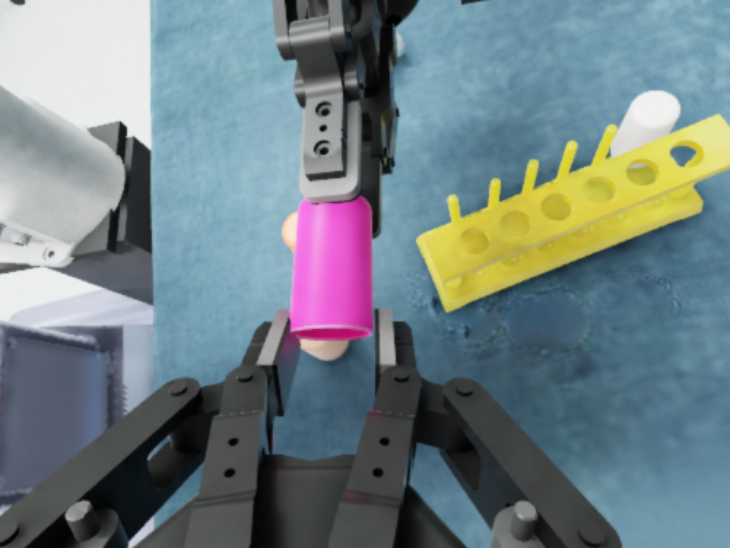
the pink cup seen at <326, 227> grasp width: 29 mm
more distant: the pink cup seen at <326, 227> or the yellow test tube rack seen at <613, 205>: the yellow test tube rack
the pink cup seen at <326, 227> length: 56 mm
